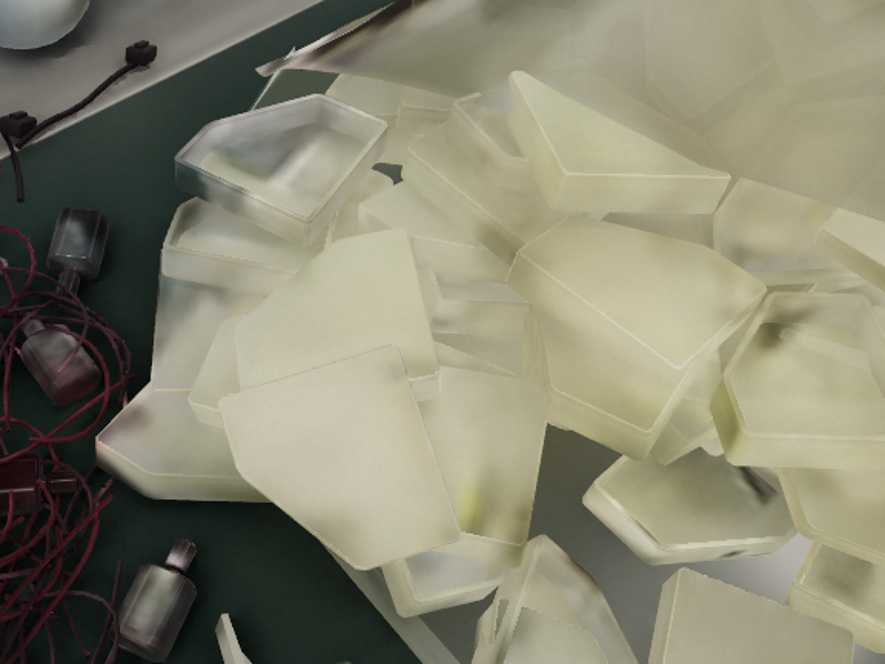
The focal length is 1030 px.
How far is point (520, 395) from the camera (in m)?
0.26
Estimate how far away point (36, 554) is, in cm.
26.1
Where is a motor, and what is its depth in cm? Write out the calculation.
Position in the image: (139, 615)
Opposite edges: (133, 653), (187, 539)
Size in pixels = √((187 - 133)² + (653 - 539)²) = 126 px
Physical size ≈ 3.0 cm
Depth = focal length × physical size / size in pixels = 1030 × 3.0 / 126 = 24.5 cm
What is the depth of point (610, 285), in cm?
24.4
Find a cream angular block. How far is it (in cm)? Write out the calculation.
Position in the image: (381, 466)
Opposite edges: (305, 370), (371, 568)
Size in pixels = √((371 - 305)² + (568 - 370)²) = 209 px
Physical size ≈ 4.7 cm
Depth = focal length × physical size / size in pixels = 1030 × 4.7 / 209 = 23.2 cm
